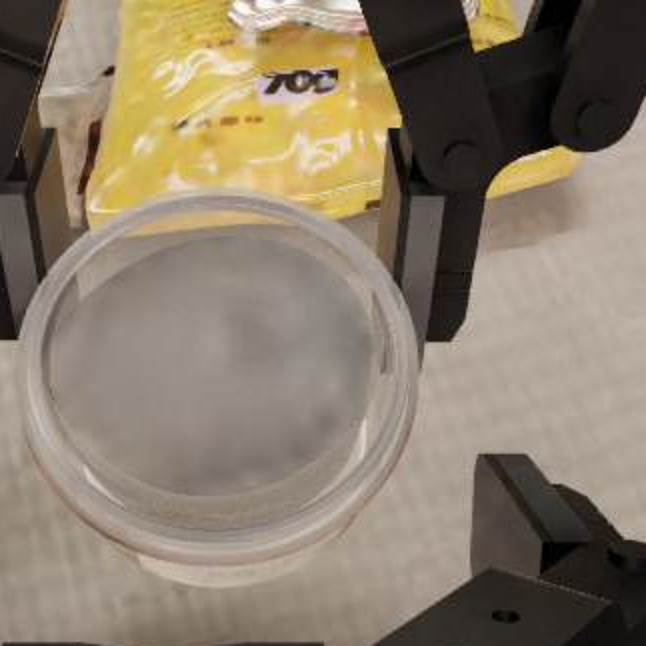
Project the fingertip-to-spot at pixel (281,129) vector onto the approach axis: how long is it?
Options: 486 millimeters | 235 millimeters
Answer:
235 millimeters
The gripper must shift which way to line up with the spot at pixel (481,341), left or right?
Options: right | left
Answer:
right
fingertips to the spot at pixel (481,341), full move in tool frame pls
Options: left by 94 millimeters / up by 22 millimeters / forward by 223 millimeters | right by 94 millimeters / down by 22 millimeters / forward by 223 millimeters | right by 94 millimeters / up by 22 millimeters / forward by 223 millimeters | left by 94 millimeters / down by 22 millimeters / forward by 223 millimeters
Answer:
right by 94 millimeters / down by 22 millimeters / forward by 223 millimeters
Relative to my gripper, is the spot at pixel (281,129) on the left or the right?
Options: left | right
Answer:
right
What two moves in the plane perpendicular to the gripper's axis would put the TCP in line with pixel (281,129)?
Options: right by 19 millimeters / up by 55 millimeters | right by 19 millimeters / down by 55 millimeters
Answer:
right by 19 millimeters / up by 55 millimeters
